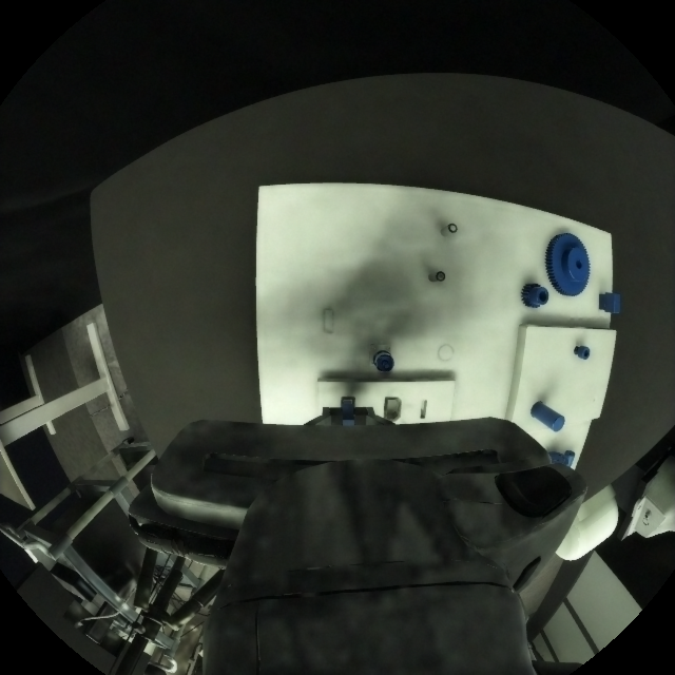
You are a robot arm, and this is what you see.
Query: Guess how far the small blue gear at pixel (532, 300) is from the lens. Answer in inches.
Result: 8.1 in
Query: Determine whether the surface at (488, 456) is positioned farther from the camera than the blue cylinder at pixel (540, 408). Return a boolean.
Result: false
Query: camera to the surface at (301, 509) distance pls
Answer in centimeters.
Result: 6.1 cm
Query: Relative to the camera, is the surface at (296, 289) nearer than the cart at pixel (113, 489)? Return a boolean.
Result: true
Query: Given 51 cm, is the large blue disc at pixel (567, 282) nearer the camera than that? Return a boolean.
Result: true
